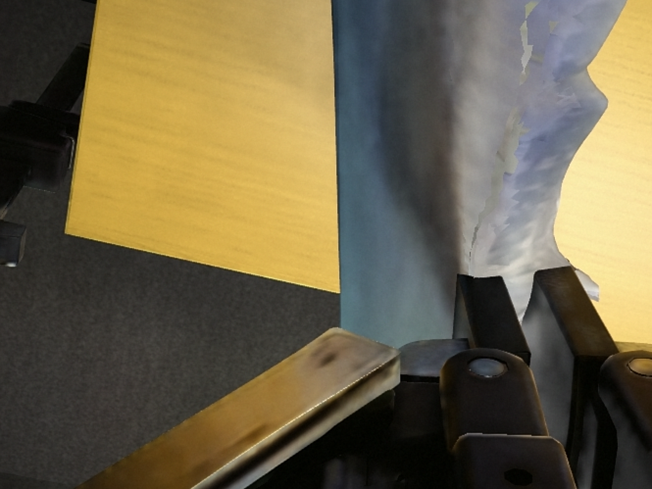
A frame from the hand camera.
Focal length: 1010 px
The spot at pixel <62, 24> closer than 80 inches to the lens? Yes or no? Answer: yes
the depth at the spot at pixel <326, 120>? Answer: 16.7 inches
Depth reading at the spot at pixel <198, 468>? Answer: 4.0 inches
Could you estimate how far the spot at pixel <603, 449> is from the camera? Answer: 5.0 inches
Give the depth of the spot at pixel <283, 292> relative to the camera. Answer: 53.3 inches
For this image, determine the depth of the spot at pixel <171, 417>. Answer: 57.9 inches
